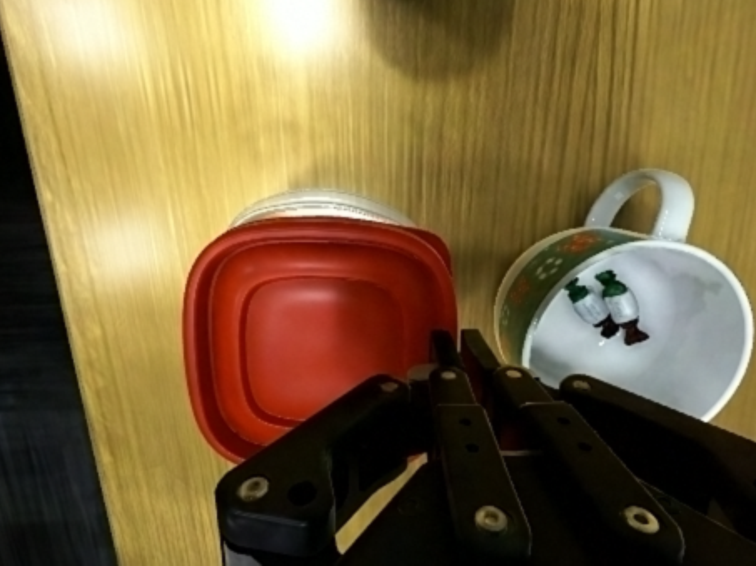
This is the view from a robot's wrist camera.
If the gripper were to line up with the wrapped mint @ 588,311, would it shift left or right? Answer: right
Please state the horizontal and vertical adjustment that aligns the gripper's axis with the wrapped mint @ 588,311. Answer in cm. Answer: right: 11.2 cm; down: 2.0 cm
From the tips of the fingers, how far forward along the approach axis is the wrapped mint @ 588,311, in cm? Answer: approximately 10.0 cm
